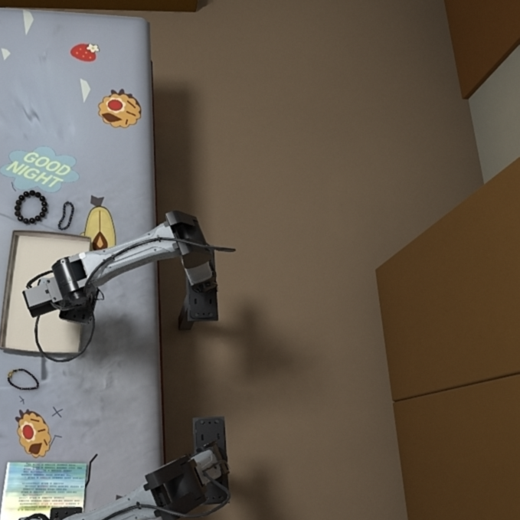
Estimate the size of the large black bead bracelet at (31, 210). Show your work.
Actual size ≈ 9.1 cm
Edge pixels: (31, 189), (31, 223)
Apparent size = 223 - 189 = 34 px
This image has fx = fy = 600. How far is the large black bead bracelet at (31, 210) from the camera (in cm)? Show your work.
Depth = focal length · actual size / apparent size = 600 · 9.1 / 34 = 160.6 cm
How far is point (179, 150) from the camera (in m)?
2.296
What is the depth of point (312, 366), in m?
2.149
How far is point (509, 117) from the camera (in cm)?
229.6
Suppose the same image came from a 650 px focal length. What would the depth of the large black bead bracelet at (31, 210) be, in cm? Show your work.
Depth = focal length · actual size / apparent size = 650 · 9.1 / 34 = 174.0 cm
